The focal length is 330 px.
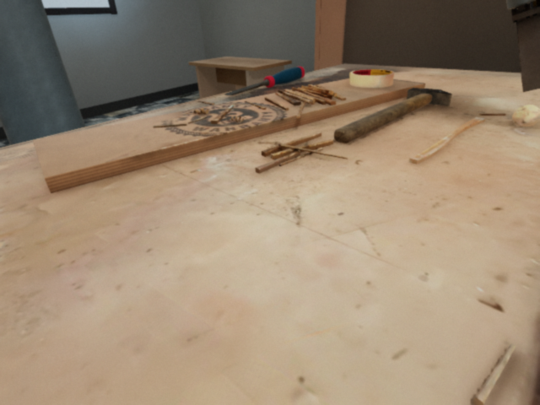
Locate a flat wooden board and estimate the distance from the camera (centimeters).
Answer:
[94, 148], 40.3 centimeters

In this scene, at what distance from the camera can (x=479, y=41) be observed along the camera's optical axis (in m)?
1.071

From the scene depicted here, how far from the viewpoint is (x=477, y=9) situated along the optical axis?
3.402ft

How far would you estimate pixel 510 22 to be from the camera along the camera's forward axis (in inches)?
39.84

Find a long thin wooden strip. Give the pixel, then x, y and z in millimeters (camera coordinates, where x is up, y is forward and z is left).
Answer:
(432,149), at (63, 387, -193)

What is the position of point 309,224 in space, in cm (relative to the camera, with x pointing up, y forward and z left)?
(-1.9, 27.0, -3.3)

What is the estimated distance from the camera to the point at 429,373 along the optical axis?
0.512ft

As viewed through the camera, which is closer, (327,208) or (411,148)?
(327,208)

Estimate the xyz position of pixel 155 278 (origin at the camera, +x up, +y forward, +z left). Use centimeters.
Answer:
(-5.2, 22.1, 7.8)

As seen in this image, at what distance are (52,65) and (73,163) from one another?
1.771 ft

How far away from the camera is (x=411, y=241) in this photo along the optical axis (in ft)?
0.803

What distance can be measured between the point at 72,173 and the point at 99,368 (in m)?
0.245

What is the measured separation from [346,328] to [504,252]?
0.137 metres

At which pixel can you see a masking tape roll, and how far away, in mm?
[369, 80], 642 mm

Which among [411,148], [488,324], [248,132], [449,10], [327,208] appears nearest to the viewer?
[488,324]

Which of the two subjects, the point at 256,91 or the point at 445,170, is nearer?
the point at 445,170

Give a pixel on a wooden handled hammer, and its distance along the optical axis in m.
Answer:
(384, 115), 0.476 m

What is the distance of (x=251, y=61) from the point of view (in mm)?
1968

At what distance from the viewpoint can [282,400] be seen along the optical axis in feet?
0.485

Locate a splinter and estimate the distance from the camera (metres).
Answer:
[499, 369], 0.152 metres

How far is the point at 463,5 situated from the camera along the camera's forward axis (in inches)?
41.32

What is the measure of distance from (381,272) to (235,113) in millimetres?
379
